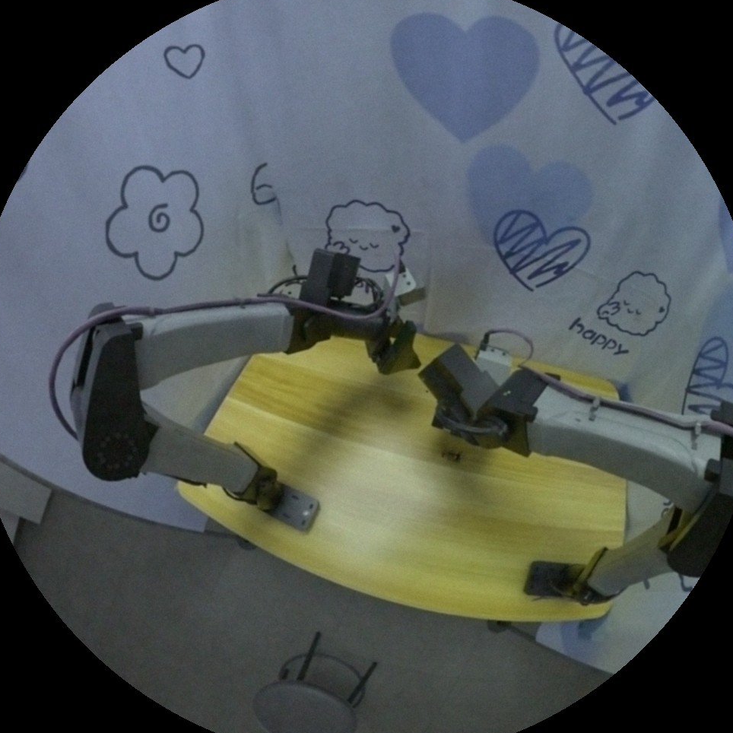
[request] depth from camera for the stool at (310, 654)
Use cm. No need to be exact. Number only.
[reply] 58
[request] Please compare the spot at pixel (64, 343) and the spot at pixel (341, 410) and say which is nearer to the camera.
[reply] spot at pixel (64, 343)
[request] Guess how far the spot at pixel (387, 573) is from the lens. Use cm. No need to be exact. Number only.
[reply] 38
[request] What is the distance between the camera and the spot at pixel (485, 365)? Use cm. No need to be exact. Number only.
[reply] 39
[request] Of the two, the spot at pixel (553, 601) and the spot at pixel (606, 417), which is closest to the camera?
[reply] spot at pixel (606, 417)
[request] For this image, determine the depth of the spot at pixel (131, 379). Use cm. No need to be exact. Number only.
[reply] 14
[request] Q: distance between the stool at (310, 654) and the spot at pixel (606, 417)? Use cm. No need to be exact. Number only.
[reply] 116
